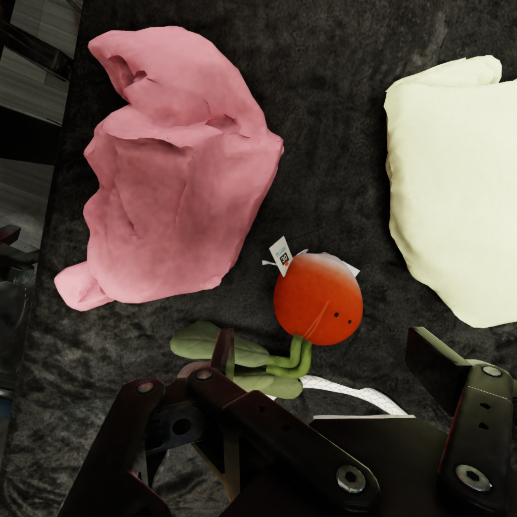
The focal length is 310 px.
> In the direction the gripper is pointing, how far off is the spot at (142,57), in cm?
roughly 5.3 cm
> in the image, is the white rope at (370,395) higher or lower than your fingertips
lower
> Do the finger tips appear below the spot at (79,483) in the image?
no
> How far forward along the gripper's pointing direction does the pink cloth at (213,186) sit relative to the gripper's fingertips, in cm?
roughly 7.8 cm
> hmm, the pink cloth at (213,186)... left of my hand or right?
left
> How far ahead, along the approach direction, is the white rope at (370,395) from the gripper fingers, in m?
roughly 0.119 m
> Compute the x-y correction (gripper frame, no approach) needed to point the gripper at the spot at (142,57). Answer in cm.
left: 9.9 cm, up: 15.2 cm
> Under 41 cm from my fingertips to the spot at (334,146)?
yes
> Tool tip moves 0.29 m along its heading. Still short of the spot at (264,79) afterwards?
no
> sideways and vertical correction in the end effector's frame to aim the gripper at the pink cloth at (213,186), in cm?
left: 6.2 cm, up: 7.8 cm
